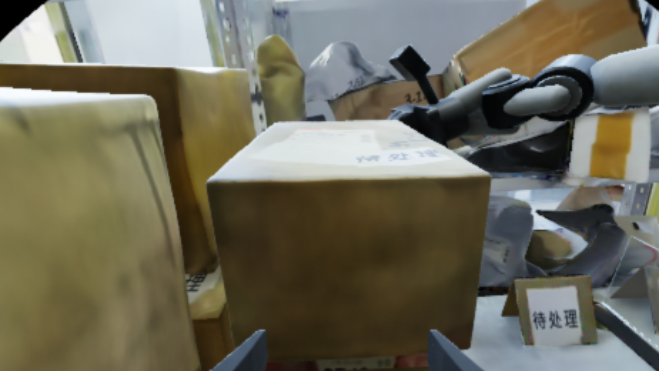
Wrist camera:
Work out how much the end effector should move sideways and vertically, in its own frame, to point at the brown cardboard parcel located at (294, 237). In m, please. To line the gripper up with the brown cardboard parcel located at (294, 237) in its own frame, it should move 0.026 m left and 0.030 m up.
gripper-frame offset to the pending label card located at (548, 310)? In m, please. The hand-frame displacement from the fingertips to the pending label card located at (548, 310) is 0.288 m right, 0.189 m down and 0.255 m forward.
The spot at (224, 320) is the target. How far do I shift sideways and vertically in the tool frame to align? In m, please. To line the gripper up with the spot at (224, 320) in its own frame, it should move 0.077 m left and 0.037 m down.
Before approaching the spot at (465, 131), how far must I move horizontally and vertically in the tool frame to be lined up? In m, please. To line the gripper up with the spot at (465, 131) in its own frame, it should move 0.158 m right and 0.063 m up.
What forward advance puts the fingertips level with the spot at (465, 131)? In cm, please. Estimated 28.1 cm.
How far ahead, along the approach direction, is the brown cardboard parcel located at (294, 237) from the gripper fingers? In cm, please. The brown cardboard parcel located at (294, 237) is 3.2 cm ahead.
